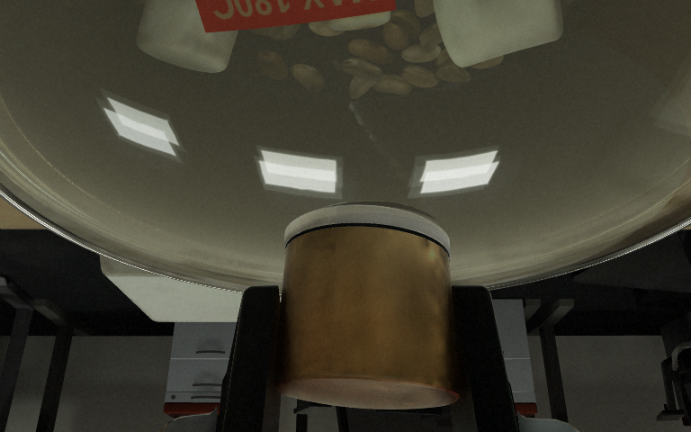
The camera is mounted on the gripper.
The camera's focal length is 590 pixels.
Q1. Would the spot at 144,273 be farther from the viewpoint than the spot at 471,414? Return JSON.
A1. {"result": true}

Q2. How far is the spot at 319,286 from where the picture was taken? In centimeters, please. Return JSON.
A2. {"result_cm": 10.7}

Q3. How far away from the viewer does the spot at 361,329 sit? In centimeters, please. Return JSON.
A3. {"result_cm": 10.1}

